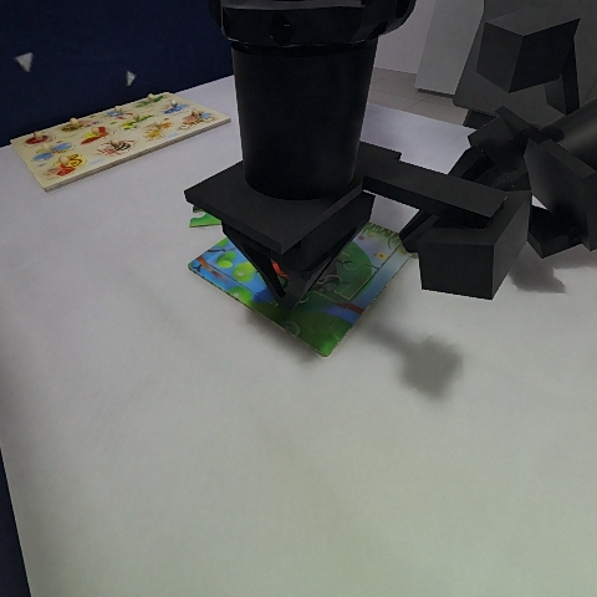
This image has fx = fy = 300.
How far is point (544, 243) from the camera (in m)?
0.199
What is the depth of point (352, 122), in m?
0.122
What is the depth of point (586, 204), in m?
0.171
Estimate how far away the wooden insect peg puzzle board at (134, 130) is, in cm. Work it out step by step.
Real size ≈ 29.6 cm
Edge pixels: (28, 166), (206, 107)
Size in the image = sqrt((206 - 28)^2 + (166 - 107)^2) = 188 px
Depth = focal length * real size / size in the image = 300 * 29.6 / 188 = 47.2 cm
